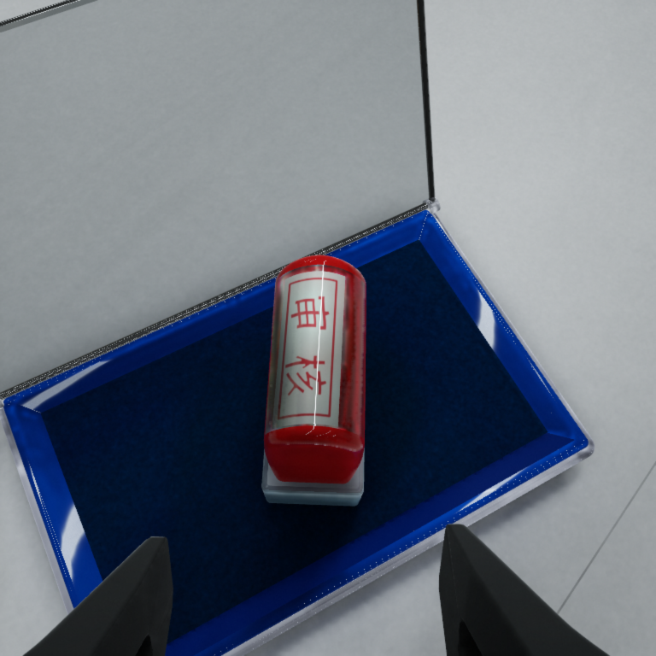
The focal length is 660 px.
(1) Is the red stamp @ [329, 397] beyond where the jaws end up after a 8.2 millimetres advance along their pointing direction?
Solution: yes
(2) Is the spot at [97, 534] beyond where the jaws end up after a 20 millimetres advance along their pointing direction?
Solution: yes
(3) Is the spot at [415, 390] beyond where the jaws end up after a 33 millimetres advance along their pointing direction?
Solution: yes
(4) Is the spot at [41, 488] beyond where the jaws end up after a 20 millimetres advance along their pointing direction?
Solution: yes
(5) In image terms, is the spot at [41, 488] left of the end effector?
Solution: yes
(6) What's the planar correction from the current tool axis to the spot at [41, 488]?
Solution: Move 68 millimetres left and 25 millimetres down.
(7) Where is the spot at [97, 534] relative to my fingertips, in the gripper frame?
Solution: Shift 52 millimetres left, 33 millimetres down and 42 millimetres forward.
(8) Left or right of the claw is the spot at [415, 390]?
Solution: I'd say right.
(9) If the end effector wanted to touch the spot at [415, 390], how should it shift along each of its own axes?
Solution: The TCP reaches the spot at [415, 390] after a tool-frame translation of 29 millimetres right, 10 millimetres down and 70 millimetres forward.
